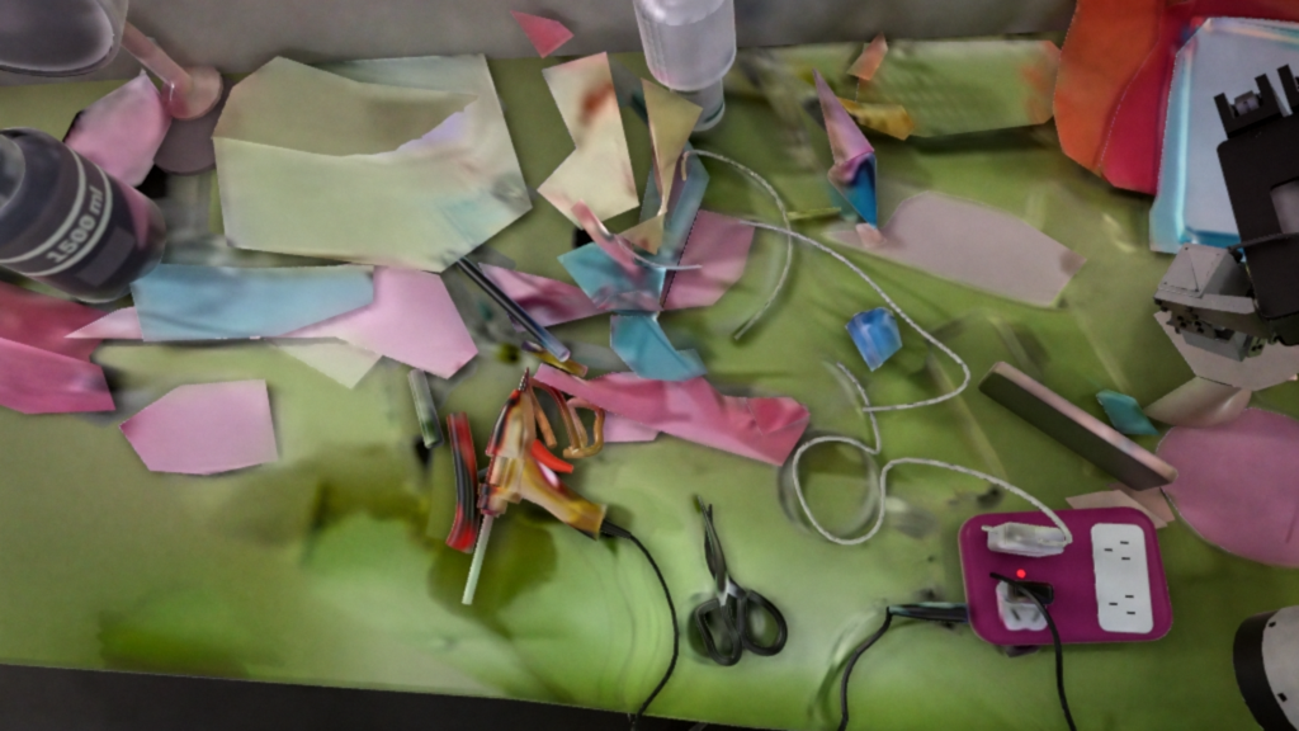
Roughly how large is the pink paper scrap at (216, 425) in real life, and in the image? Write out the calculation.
True size ≈ 14.5 cm
Endpoints: (129, 440), (271, 417)
Size in the image = √((271 - 129)² + (440 - 417)²) = 144 px
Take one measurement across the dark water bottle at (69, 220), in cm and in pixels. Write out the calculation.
True size ≈ 12.3 cm
Endpoints: (42, 282), (94, 163)
Size in the image = √((94 - 42)² + (282 - 163)²) = 130 px
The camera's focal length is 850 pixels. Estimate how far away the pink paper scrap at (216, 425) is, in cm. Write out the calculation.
Depth = focal length × true size / size in the image = 850 × 14.5 / 144 = 85.6 cm
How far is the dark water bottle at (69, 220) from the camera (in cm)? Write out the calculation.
Depth = focal length × true size / size in the image = 850 × 12.3 / 130 = 80.4 cm
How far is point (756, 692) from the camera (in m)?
0.691
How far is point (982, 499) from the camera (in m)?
0.707
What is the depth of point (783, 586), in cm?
71.0
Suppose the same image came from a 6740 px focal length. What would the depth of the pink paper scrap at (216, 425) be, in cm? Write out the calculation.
Depth = focal length × true size / size in the image = 6740 × 14.5 / 144 = 678.7 cm
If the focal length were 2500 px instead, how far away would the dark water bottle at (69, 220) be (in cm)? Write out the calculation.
Depth = focal length × true size / size in the image = 2500 × 12.3 / 130 = 236.5 cm
